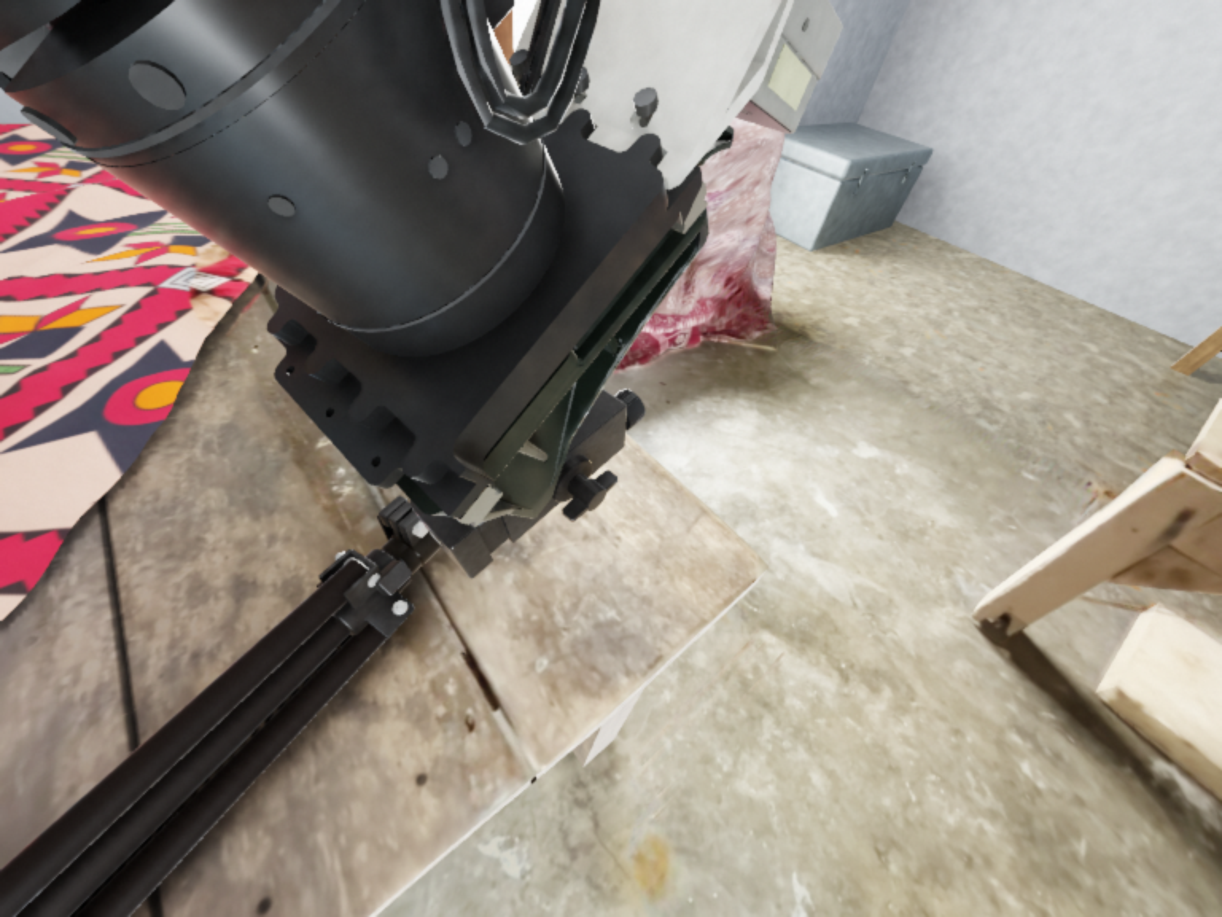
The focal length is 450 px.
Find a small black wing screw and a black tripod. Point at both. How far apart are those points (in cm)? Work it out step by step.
Small black wing screw: pixel (584, 502), depth ~ 18.5 cm
Black tripod: pixel (285, 661), depth ~ 22.0 cm
Offset across the image ~ 16.8 cm
Depth offset = 22.0 - 18.5 = 3.5 cm
Distance = sqrt(offset across the image**2 + depth offset**2) = sqrt(16.8**2 + 3.5**2) = 17.2 cm
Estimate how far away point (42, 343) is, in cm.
36.9
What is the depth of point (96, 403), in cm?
34.0
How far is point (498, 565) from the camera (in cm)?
30.4
